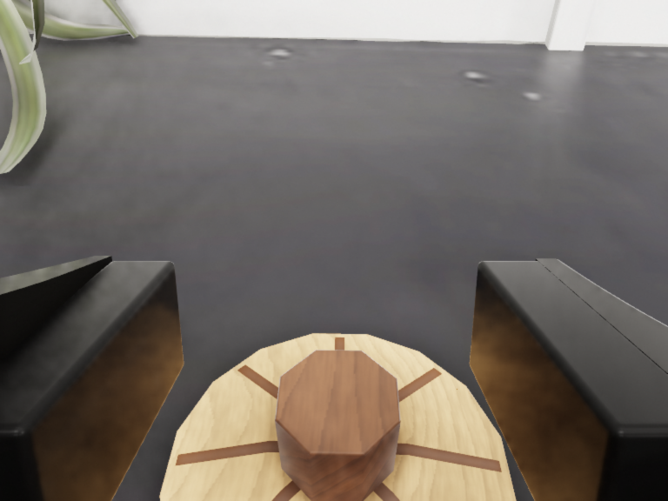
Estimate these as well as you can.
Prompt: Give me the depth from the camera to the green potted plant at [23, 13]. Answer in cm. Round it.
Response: 36

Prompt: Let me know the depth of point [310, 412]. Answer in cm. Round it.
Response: 9

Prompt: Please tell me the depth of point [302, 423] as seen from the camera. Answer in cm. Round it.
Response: 9

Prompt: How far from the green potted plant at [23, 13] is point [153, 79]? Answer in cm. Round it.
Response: 12

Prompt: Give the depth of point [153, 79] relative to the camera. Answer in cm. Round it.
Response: 33

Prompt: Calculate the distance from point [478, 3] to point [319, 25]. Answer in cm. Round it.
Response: 11

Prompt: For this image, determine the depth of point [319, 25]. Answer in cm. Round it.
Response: 38

